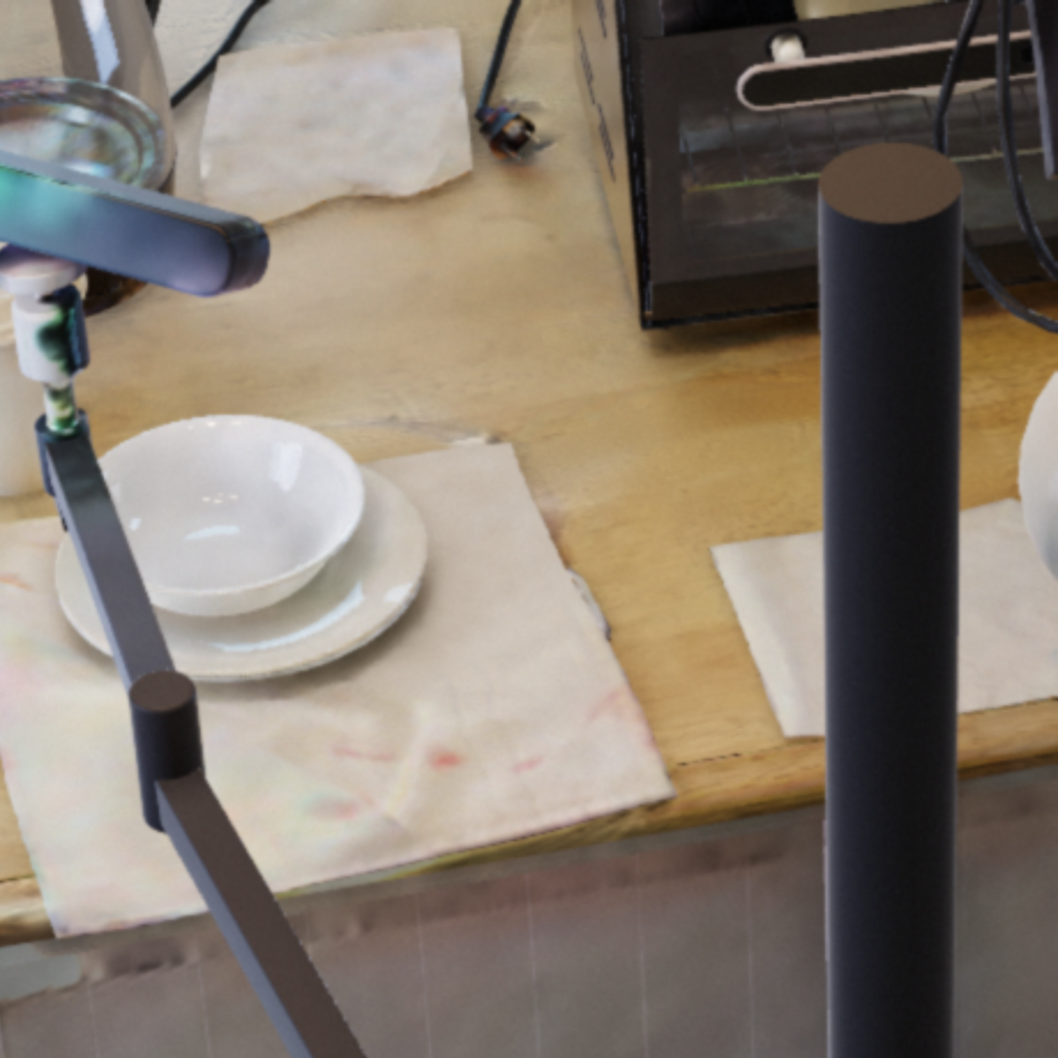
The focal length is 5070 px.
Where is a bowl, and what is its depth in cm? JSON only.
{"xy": [291, 489], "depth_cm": 238.2}
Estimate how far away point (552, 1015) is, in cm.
233.7
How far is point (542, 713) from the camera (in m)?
2.26
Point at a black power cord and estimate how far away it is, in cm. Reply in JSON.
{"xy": [503, 141], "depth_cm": 261.4}
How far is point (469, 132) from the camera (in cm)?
263.5
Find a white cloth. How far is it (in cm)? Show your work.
Pixel: (289, 137)
Endpoints: (200, 142), (467, 113)
Apparent size = √((467 − 200)² + (142 − 113)²) = 269 px
Physical size ≈ 14.0 cm
Distance from the camera = focal length × physical size / apparent size = 5070 × 14.0 / 269 = 263.9 cm
